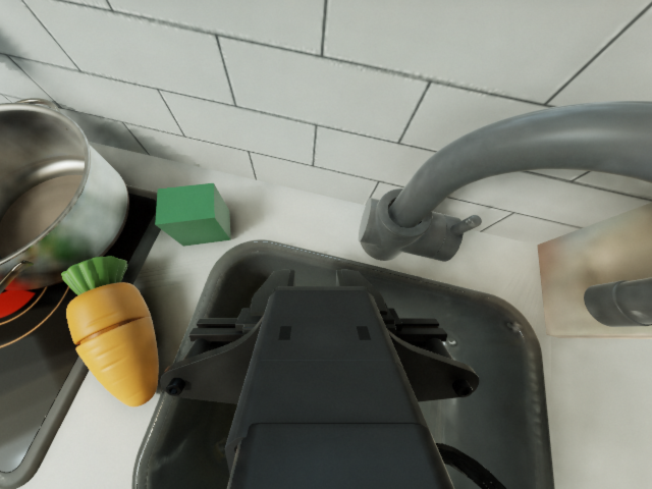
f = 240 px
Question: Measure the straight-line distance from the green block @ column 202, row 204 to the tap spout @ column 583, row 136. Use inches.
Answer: 6.9 inches.

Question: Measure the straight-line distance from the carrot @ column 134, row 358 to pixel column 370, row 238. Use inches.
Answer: 6.2 inches.

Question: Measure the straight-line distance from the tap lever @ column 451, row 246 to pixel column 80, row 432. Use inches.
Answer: 10.0 inches.

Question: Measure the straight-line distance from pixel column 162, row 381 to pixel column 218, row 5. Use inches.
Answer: 5.6 inches.

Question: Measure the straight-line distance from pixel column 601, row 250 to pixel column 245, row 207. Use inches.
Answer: 9.7 inches.

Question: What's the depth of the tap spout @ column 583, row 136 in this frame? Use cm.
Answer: 7.5 centimetres.

